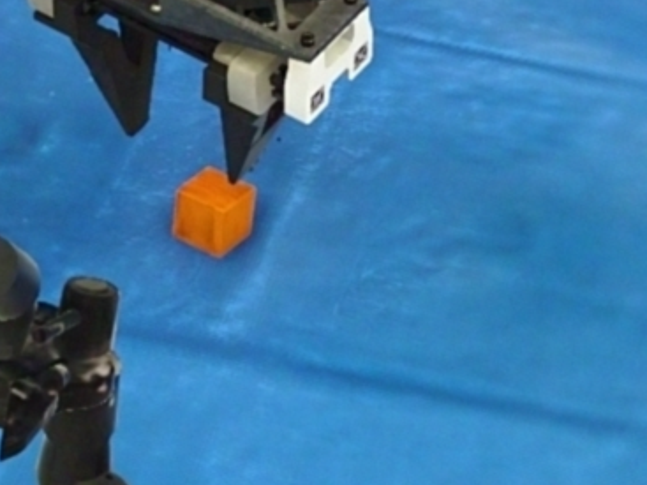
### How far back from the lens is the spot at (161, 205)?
About 1197 millimeters

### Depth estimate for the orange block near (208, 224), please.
About 1163 millimeters

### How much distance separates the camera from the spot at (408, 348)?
About 1132 millimeters

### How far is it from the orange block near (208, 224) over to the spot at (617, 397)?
About 192 millimeters

